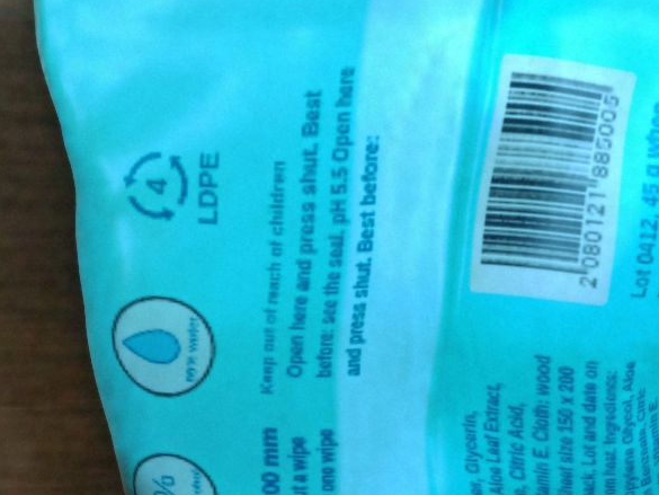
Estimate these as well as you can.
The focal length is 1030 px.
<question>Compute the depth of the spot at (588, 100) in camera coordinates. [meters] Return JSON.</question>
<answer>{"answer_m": 0.106}</answer>
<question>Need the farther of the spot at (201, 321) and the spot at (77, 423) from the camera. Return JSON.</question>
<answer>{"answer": "spot at (77, 423)"}</answer>
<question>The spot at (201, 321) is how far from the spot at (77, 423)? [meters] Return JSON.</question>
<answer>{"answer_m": 0.040}</answer>
